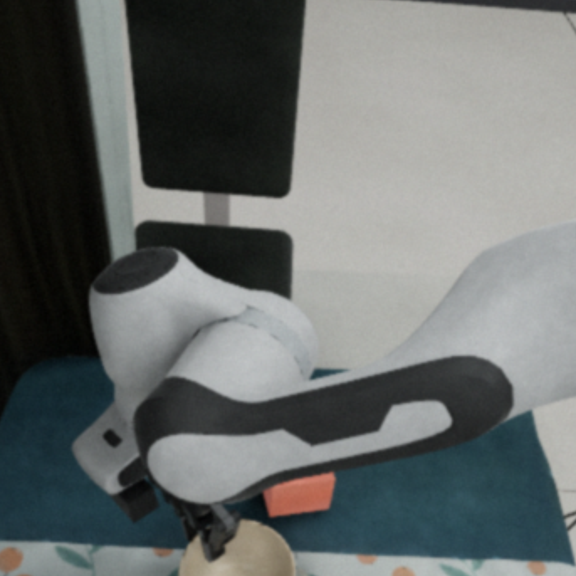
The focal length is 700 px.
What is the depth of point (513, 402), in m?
0.417
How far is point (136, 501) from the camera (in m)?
0.585
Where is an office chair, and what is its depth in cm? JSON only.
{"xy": [247, 32], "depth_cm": 133.2}
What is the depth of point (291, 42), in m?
1.347
